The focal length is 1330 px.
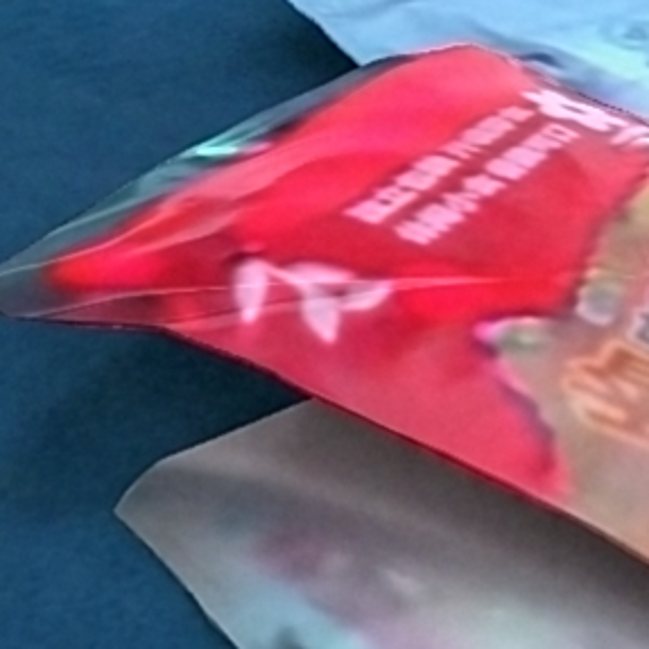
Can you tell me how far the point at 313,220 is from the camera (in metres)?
0.233

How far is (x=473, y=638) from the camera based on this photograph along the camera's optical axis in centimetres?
19.1

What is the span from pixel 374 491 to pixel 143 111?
150 mm

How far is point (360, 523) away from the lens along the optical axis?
0.212m

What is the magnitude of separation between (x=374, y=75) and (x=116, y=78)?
8.4 cm

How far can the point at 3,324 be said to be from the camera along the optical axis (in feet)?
0.854

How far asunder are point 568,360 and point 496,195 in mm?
48

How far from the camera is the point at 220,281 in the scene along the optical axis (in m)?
0.217

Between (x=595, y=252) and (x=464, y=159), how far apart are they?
0.118 feet

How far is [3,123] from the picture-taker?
32.6 cm

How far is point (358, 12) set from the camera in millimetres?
343

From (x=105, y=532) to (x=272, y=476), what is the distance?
2.9cm

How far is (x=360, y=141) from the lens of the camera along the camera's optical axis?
263 millimetres

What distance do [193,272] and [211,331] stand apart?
0.46 inches

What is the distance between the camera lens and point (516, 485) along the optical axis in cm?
19.4

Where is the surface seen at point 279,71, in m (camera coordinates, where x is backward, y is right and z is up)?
(-0.353, -0.012, 0.068)

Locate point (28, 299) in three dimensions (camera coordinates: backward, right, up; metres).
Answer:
(-0.211, -0.047, 0.004)

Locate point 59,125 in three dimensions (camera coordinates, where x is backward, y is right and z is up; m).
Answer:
(-0.326, -0.066, 0.049)
